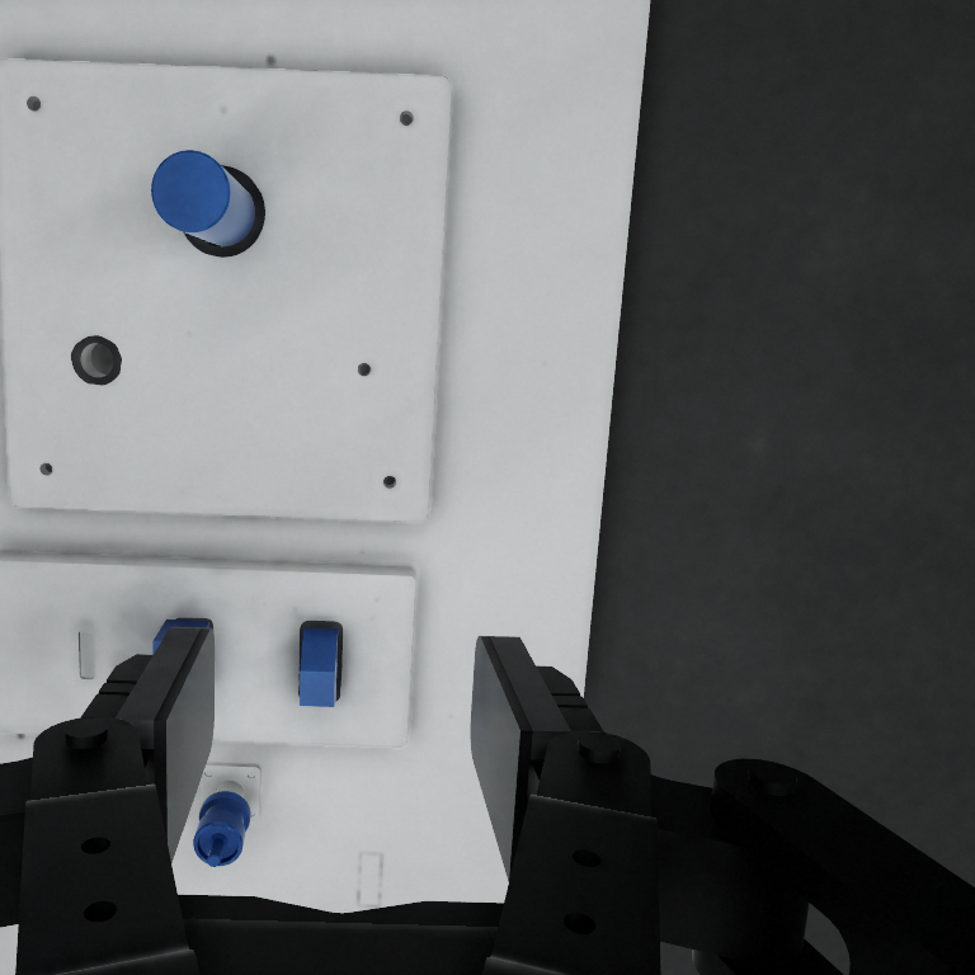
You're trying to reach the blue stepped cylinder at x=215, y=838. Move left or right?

left

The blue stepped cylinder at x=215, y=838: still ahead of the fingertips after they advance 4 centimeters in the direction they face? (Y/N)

Y

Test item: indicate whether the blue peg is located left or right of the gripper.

Left, judging by the image.

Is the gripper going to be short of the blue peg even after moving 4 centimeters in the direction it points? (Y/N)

Y

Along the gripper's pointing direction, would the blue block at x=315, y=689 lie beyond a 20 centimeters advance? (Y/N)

N

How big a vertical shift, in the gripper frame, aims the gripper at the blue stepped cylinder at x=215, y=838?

You need 7.6 centimeters down.

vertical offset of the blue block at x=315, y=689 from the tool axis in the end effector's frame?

You'd move 3.4 centimeters down.

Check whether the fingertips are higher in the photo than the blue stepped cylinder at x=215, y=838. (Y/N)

Y.

